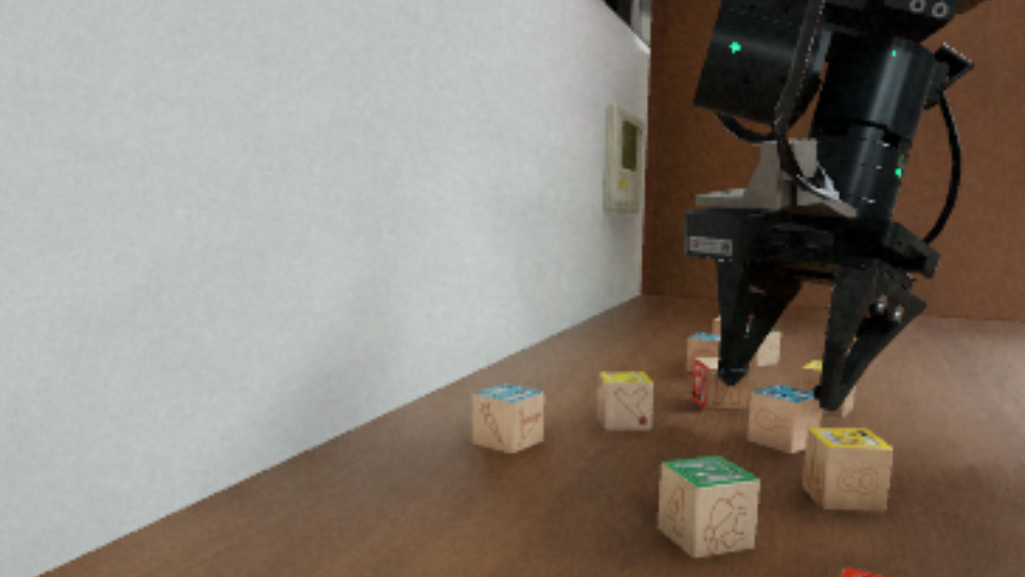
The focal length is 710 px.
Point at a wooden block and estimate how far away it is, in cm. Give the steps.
Location: (863, 463)
Edge pixels: (844, 509), (850, 428)
Size in pixels = sqrt((850 - 844)^2 + (509 - 428)^2) = 81 px
True size: about 3.9 cm
Distance = focal length * true size / size in pixels = 710 * 3.9 / 81 = 34.2 cm
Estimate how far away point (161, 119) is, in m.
0.278
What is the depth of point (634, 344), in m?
0.710
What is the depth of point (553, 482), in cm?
34.5
